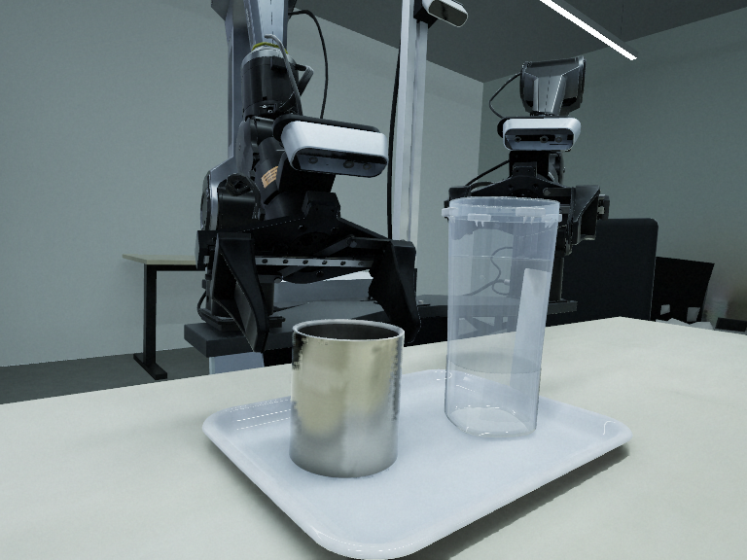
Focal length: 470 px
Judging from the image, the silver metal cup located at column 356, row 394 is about 10.4 cm long.
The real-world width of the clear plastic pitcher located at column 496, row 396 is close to 7.0 cm.
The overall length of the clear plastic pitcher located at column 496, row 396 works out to 16.8 cm.
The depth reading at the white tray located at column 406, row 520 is 23.0 cm.
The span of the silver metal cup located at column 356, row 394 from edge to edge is 6.6 cm.
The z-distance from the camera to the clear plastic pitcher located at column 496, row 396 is 32.8 cm.
